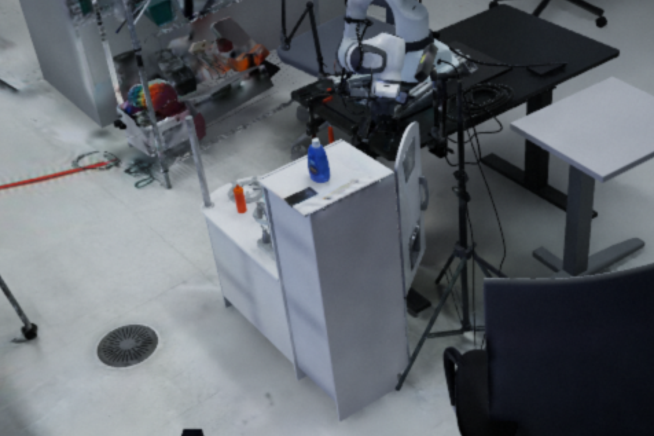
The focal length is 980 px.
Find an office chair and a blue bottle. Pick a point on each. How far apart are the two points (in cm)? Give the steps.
Office chair: at (584, 435), depth ≈ 213.6 cm
Blue bottle: at (316, 172), depth ≈ 274.8 cm
Offset in the image plane ≈ 85.4 cm
Depth offset = 274.8 − 213.6 = 61.2 cm
Straight-line distance = √(offset in the image plane² + depth offset²) = √(85.4² + 61.2²) = 105.1 cm
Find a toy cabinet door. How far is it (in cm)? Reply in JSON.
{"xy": [411, 229], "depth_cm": 300.9}
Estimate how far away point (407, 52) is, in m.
3.249
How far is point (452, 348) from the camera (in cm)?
232.6
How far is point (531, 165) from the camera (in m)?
3.927
